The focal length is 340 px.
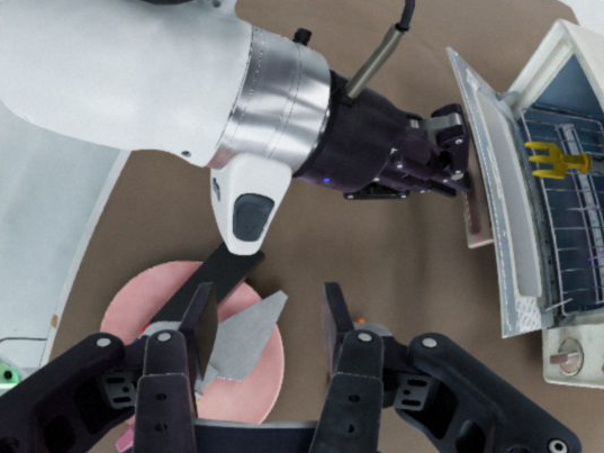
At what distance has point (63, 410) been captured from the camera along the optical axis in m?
0.062

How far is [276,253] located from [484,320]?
254 millimetres

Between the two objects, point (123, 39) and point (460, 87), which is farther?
point (460, 87)

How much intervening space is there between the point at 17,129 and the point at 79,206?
16.93 inches

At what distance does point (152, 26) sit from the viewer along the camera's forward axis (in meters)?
0.118

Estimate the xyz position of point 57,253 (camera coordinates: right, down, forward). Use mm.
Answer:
(-872, 106, 997)

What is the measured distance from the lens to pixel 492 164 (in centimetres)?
26.6

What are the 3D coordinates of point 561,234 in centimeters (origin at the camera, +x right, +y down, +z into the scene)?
(33.2, 1.3, 34.6)

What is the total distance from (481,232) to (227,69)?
9.33 inches

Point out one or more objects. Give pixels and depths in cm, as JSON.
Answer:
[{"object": "fork handle", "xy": [602, 161], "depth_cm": 29.9}, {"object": "yellow fork", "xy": [573, 162], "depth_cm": 30.9}]

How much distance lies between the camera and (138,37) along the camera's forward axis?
0.116m

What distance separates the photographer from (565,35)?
0.828 ft

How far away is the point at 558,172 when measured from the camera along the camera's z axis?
1.019ft

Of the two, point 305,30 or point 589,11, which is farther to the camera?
point 589,11

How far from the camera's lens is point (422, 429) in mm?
84

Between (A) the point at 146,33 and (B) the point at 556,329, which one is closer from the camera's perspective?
(A) the point at 146,33

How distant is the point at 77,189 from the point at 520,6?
1441 mm

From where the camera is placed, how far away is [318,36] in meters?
0.458
